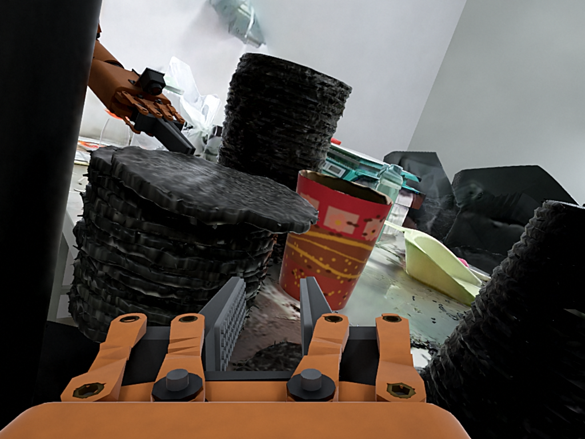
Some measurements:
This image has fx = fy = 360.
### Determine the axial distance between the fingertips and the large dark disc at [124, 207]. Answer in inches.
5.1in

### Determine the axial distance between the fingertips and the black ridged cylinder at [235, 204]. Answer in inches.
4.1in

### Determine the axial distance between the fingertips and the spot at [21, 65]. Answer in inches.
5.4in

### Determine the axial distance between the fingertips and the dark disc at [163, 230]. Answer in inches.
4.9in

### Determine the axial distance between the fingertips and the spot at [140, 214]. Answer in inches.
5.0in

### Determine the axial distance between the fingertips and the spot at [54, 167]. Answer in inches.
7.4in

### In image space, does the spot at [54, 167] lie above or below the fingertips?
above

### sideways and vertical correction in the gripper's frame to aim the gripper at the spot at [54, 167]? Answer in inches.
left by 9.2in, up by 3.0in

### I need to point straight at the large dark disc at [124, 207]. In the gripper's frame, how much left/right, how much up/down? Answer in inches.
left by 5.3in, up by 1.5in

